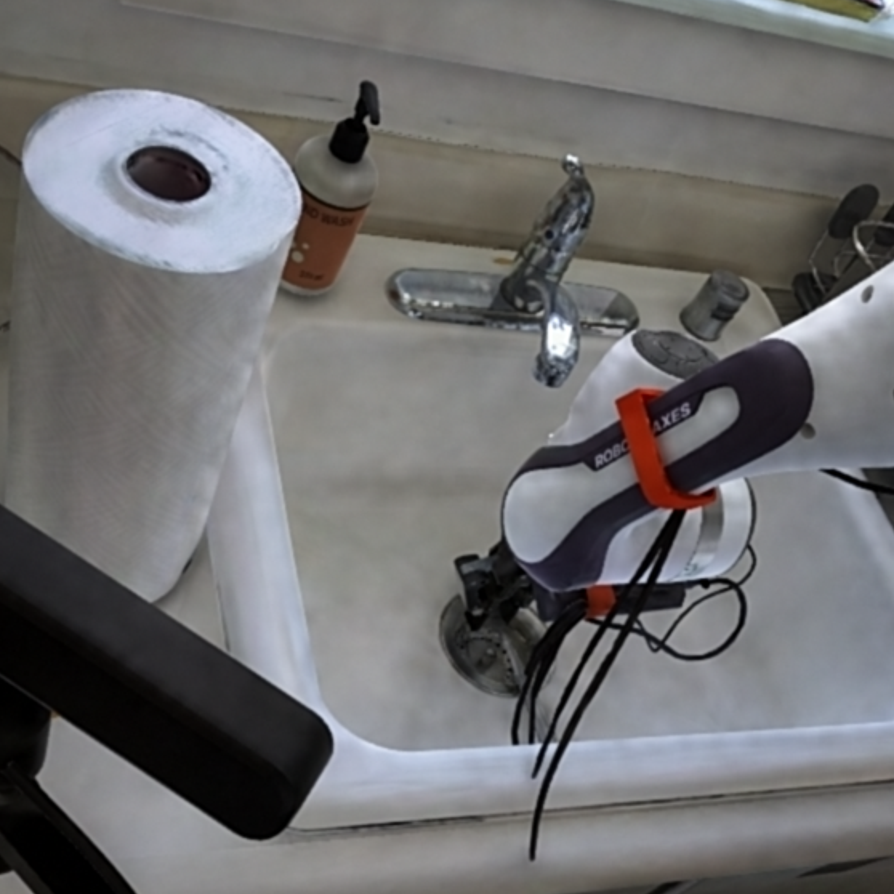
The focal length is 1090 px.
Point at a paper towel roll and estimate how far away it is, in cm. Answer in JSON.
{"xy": [127, 455], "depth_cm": 58.5}
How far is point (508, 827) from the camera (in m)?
0.705
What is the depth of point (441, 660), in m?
1.002
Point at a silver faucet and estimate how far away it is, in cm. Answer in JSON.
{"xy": [420, 300], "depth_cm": 94.5}
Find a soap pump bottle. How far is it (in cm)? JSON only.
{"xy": [326, 225], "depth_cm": 85.2}
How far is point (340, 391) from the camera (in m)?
0.978
